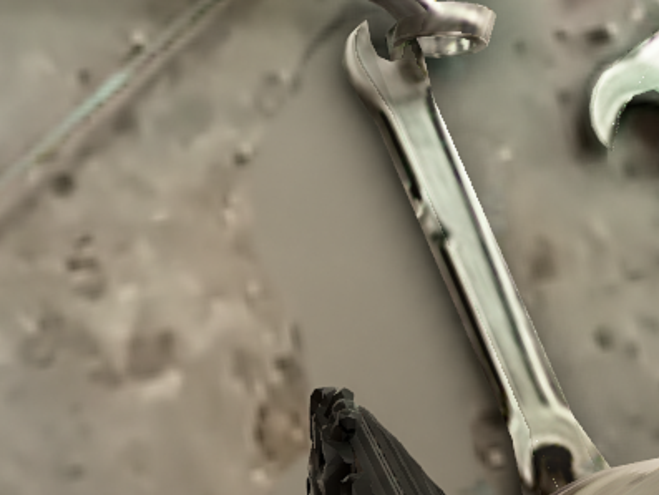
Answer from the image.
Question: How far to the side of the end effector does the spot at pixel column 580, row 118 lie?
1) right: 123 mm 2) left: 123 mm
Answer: 1

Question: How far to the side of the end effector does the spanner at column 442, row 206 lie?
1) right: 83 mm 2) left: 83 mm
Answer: 1

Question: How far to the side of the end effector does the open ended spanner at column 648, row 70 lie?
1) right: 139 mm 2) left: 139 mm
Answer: 1

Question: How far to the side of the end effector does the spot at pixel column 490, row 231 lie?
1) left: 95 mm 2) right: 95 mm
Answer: 2

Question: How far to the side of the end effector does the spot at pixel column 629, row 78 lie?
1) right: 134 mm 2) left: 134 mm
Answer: 1

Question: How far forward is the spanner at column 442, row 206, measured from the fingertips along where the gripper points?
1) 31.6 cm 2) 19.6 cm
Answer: 2

